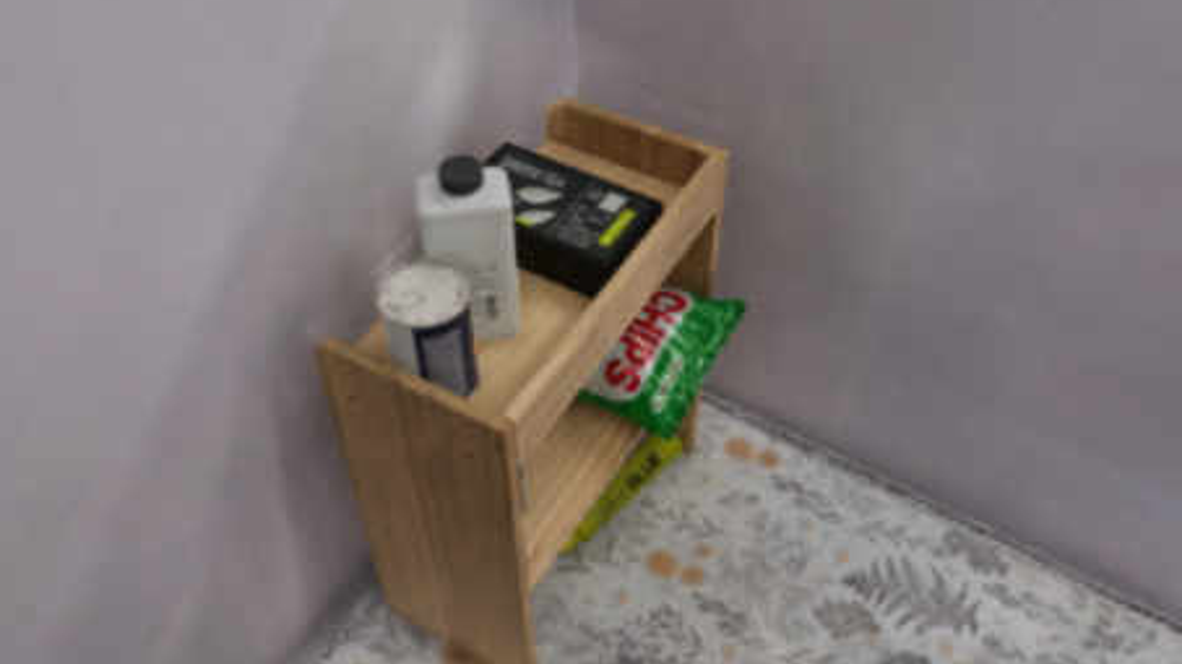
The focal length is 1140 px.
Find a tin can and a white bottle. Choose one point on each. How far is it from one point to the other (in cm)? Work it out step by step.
Tin can: at (441, 308), depth ~ 91.6 cm
White bottle: at (477, 246), depth ~ 94.2 cm
Difference in the image plane ~ 6.1 cm
Depth difference = 94.2 - 91.6 = 2.6 cm
Straight-line distance = sqrt(difference in the image plane**2 + depth difference**2) = sqrt(6.1**2 + 2.6**2) = 6.6 cm
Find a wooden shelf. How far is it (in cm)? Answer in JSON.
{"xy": [443, 514], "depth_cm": 107.4}
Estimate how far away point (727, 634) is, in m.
1.314
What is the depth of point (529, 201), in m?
1.072
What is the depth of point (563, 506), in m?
1.178
